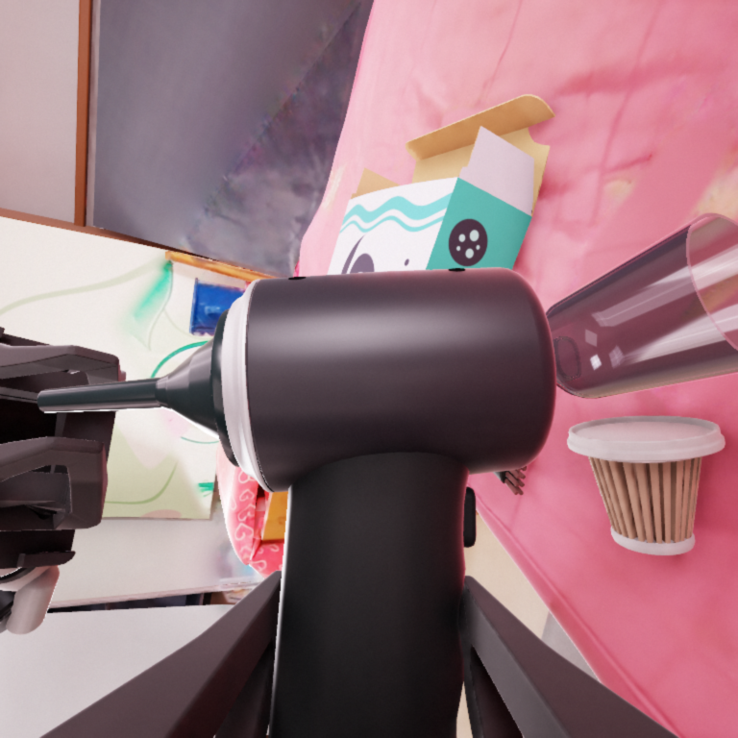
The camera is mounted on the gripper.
how far is it the surface at (334,105) to the beige pleated filter at (648,519) Answer: about 671 mm
Estimate the camera's range to the beige pleated filter at (648,519). Answer: about 152 mm
Estimate the camera's range to the surface at (380,651). Answer: about 82 mm
How far back from the lens is the surface at (192,104)? Answer: about 659 mm
Give the depth of the surface at (52,482) relative to the camera. Answer: about 168 mm
Work out how far the surface at (219,128) is from the surface at (159,140). Answer: about 106 mm
